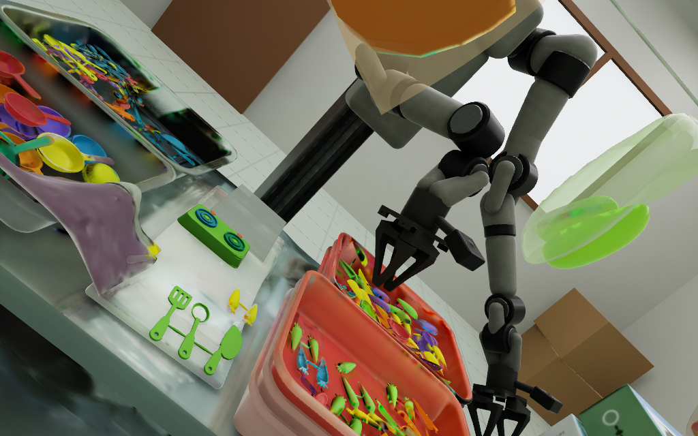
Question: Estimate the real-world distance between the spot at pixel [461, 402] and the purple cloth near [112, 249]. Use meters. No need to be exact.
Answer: 0.45 m

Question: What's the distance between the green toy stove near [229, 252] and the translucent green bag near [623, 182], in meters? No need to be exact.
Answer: 0.40 m

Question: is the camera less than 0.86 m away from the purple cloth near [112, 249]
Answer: Yes

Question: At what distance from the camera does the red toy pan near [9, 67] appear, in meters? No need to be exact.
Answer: 0.49 m

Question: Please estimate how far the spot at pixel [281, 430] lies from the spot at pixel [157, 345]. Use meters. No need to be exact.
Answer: 0.12 m

